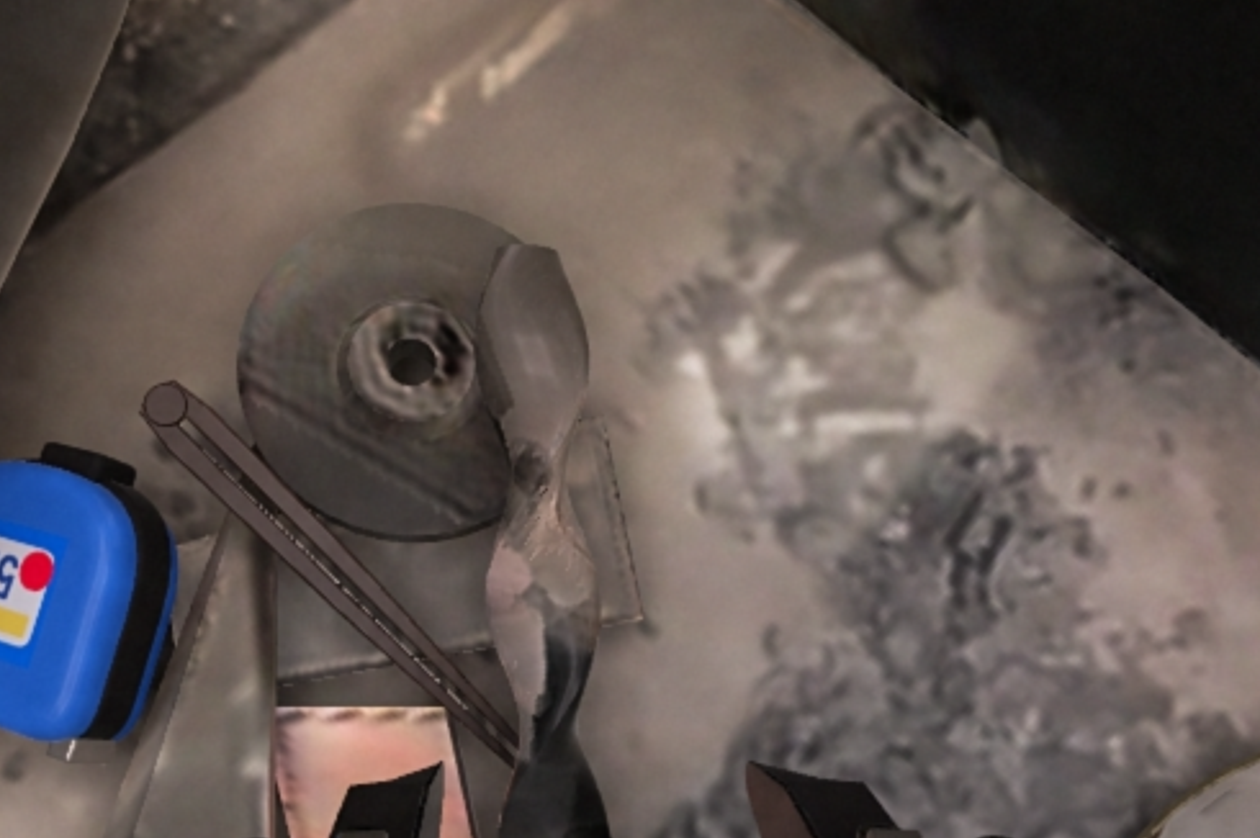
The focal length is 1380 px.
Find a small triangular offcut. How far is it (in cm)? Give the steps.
Position in the image: (201, 731)
Edges: (144, 728), (274, 778)
Apparent span = sqrt((274 - 144)^2 + (778 - 728)^2) = 139 px
Real span ≈ 3.4 cm
Depth = focal length * real span / apparent span = 1380 * 3.4 / 139 = 33.8 cm
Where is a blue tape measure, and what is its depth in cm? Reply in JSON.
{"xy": [45, 638], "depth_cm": 30.6}
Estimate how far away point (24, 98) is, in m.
0.268
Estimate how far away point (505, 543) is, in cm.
30.2
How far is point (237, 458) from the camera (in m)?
0.317
